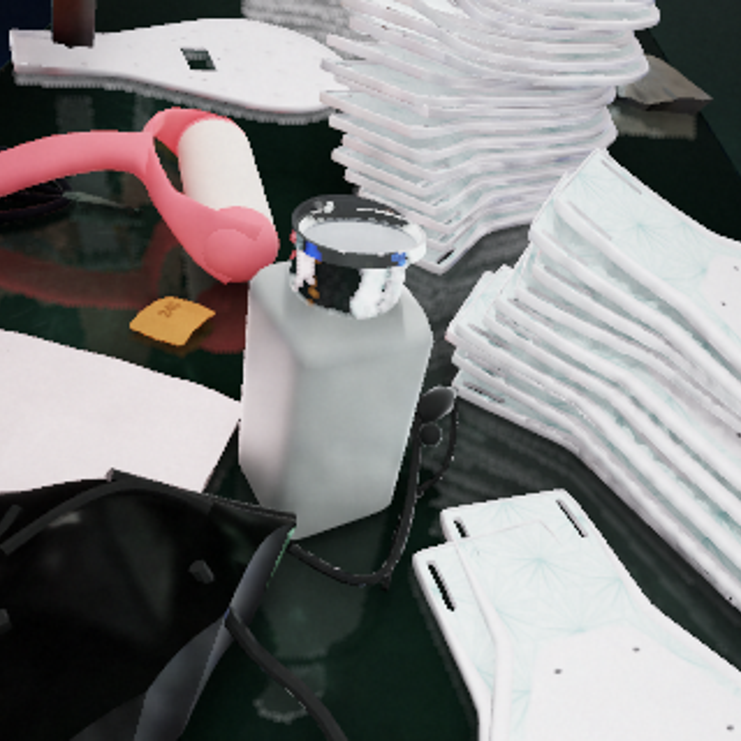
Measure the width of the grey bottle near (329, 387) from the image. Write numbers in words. three inches
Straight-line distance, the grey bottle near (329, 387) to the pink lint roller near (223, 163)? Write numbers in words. nine inches
